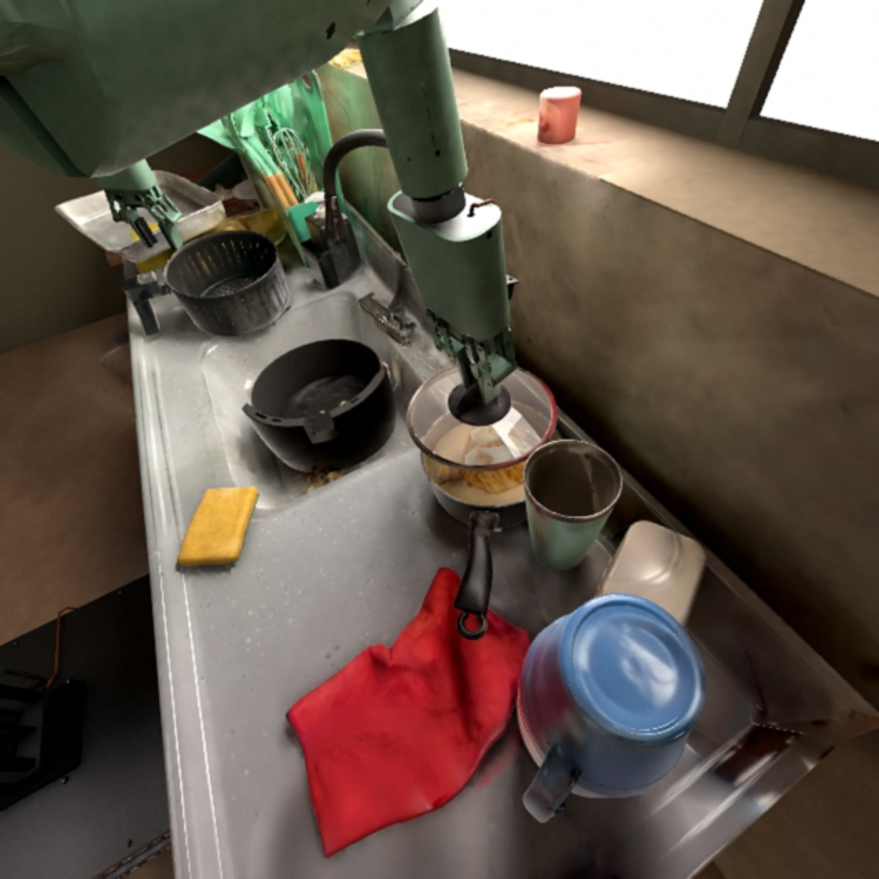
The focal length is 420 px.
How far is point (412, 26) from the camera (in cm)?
20.5
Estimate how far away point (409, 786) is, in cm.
37.2
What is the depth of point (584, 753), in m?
0.225
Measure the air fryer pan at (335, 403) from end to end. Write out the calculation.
True size ≈ 22.8 cm
Opposite edges: (262, 438), (388, 375)
Size in pixels = sqrt((388 - 262)^2 + (438 - 375)^2) = 141 px
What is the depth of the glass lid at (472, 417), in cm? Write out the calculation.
True size ≈ 17.1 cm
Opposite edges: (406, 416), (557, 420)
Size in pixels = sqrt((557 - 406)^2 + (420 - 416)^2) = 151 px
Distance = focal length * true size / size in pixels = 420 * 17.1 / 151 = 47.6 cm
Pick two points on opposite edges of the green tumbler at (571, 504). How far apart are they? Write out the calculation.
True size ≈ 7.8 cm
Opposite edges: (526, 504), (614, 504)
Size in pixels = 614 - 526 = 88 px
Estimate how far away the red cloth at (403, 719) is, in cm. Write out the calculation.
True size ≈ 15.5 cm
Opposite edges: (349, 662), (465, 786)
Size in pixels = sqrt((465 - 349)^2 + (786 - 662)^2) = 170 px
Distance = focal length * true size / size in pixels = 420 * 15.5 / 170 = 38.3 cm
